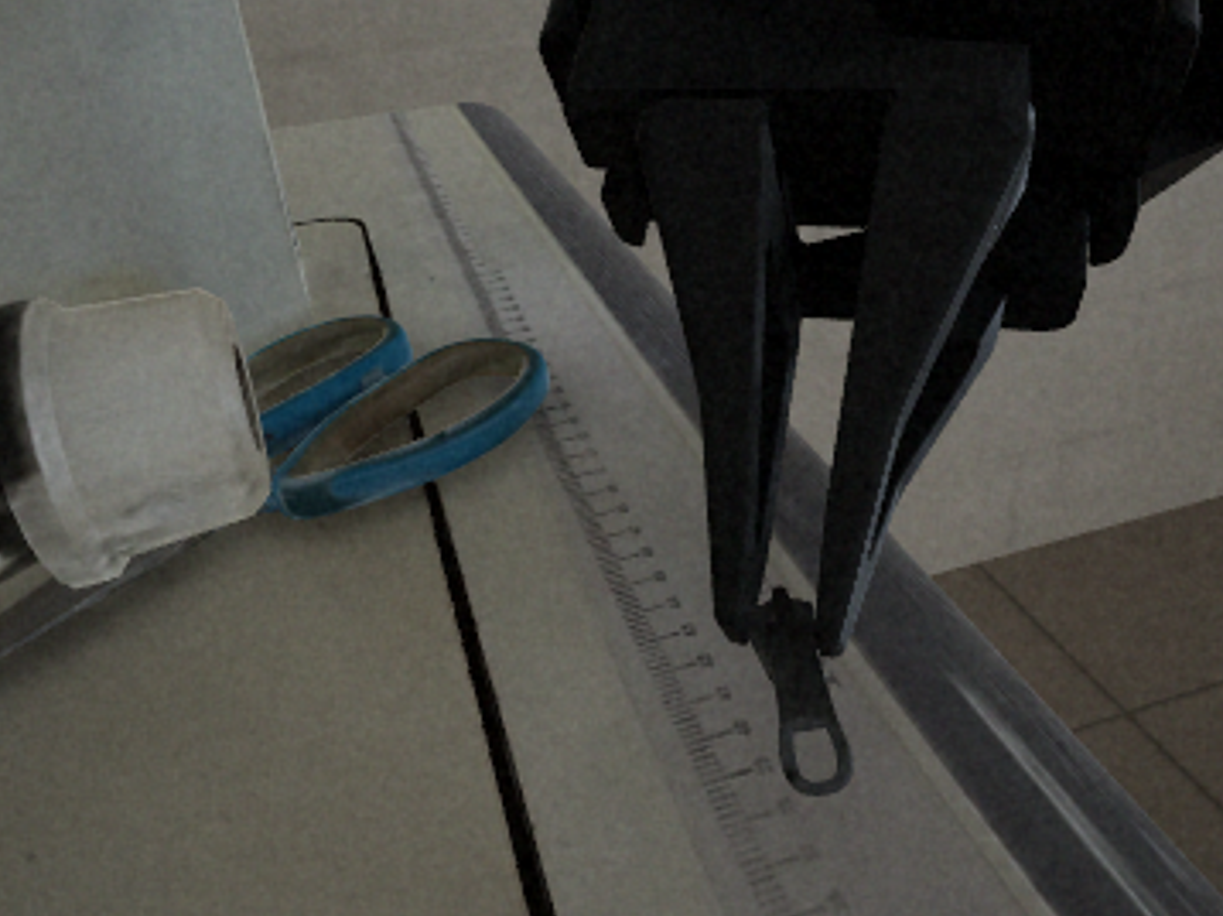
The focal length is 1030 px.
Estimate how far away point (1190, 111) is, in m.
0.453
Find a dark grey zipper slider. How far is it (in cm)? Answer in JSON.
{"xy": [797, 685], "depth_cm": 14.6}
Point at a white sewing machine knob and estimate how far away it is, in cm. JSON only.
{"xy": [134, 476], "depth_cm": 6.1}
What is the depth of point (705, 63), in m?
0.160
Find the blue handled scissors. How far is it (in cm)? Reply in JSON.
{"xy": [336, 428], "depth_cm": 29.0}
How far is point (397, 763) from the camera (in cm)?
19.9
